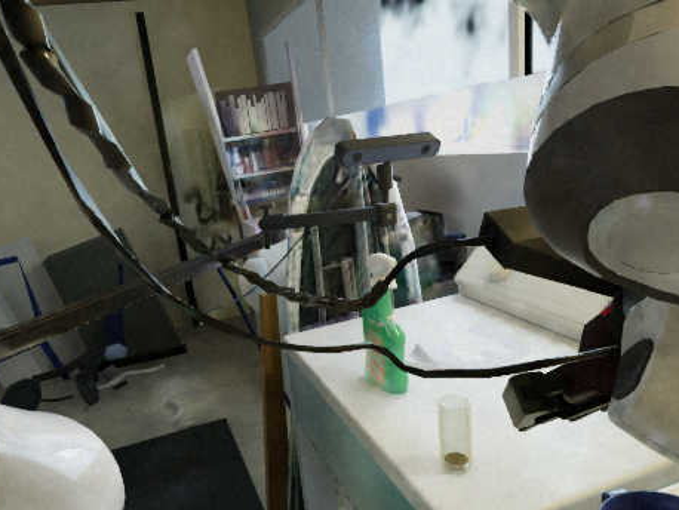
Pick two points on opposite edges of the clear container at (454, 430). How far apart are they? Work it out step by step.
Real size ≈ 10.7 cm
Edge pixels: (453, 394), (456, 472)
Apparent size = √((456 − 453)² + (472 − 394)²) = 78 px
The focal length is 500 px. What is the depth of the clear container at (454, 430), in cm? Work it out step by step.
Depth = focal length × real size ÷ apparent size = 500 × 10.7 ÷ 78 = 68.6 cm
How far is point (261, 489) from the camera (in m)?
2.153
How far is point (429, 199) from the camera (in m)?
2.116
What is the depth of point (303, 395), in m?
1.179
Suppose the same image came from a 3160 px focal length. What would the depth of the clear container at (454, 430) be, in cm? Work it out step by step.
Depth = focal length × real size ÷ apparent size = 3160 × 10.7 ÷ 78 = 433.5 cm
